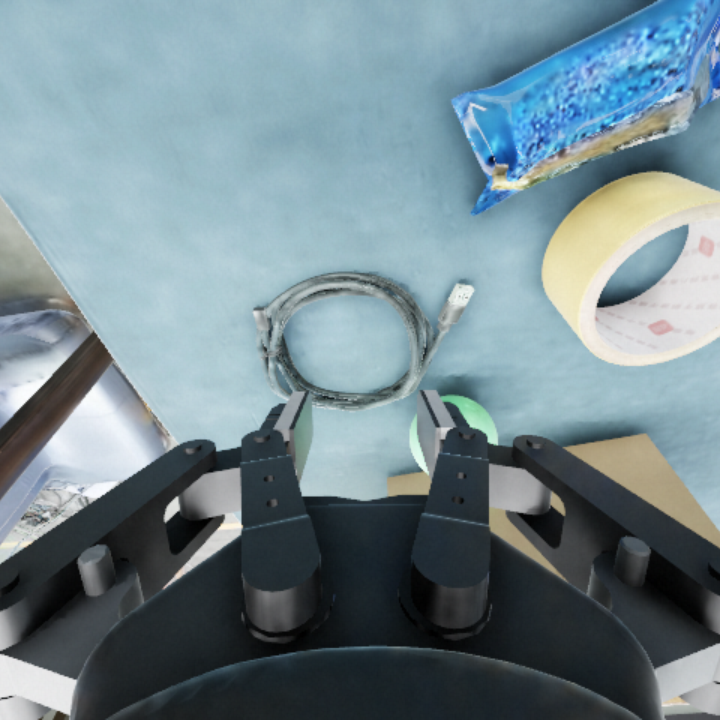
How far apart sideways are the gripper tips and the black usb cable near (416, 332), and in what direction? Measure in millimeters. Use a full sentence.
Lining my fingers up with the black usb cable near (416, 332) takes a sideways move of 34 millimeters to the right.
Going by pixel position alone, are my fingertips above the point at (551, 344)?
No.
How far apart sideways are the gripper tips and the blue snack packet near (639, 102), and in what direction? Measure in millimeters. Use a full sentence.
Lining my fingers up with the blue snack packet near (639, 102) takes a sideways move of 110 millimeters to the right.
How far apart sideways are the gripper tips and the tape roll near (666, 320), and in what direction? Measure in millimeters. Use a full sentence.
Lining my fingers up with the tape roll near (666, 320) takes a sideways move of 178 millimeters to the right.
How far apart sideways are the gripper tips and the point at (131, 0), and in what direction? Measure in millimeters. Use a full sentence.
Lining my fingers up with the point at (131, 0) takes a sideways move of 97 millimeters to the left.
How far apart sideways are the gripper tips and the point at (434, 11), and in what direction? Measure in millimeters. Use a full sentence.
Lining my fingers up with the point at (434, 11) takes a sideways move of 30 millimeters to the right.
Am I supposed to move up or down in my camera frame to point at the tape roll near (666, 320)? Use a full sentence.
In the wrist camera image, pointing straight at the tape roll near (666, 320) requires the gripper to move up.
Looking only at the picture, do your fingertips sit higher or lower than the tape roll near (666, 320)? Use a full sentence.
The fingertips are lower in the picture.
